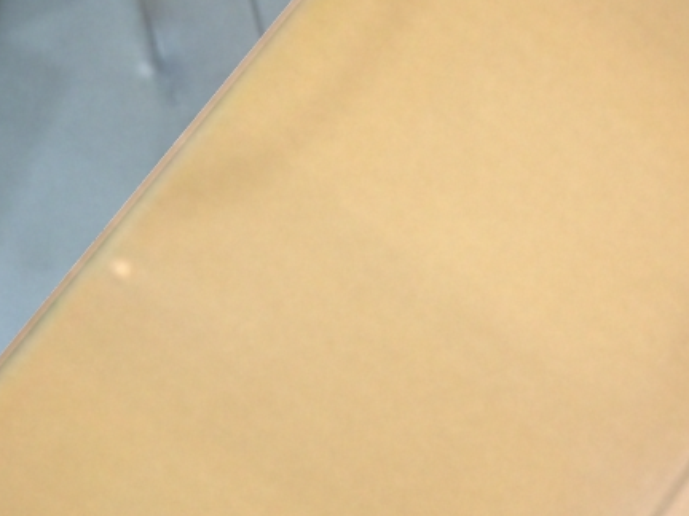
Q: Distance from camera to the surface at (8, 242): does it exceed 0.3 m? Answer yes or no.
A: yes
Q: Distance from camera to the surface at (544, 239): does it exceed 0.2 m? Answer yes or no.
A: yes
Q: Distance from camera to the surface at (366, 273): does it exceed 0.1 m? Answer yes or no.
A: yes
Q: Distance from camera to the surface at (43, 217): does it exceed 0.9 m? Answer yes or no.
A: no
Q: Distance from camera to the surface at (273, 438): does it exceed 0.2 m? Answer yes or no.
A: yes
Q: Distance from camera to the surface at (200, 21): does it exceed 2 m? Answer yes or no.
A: no
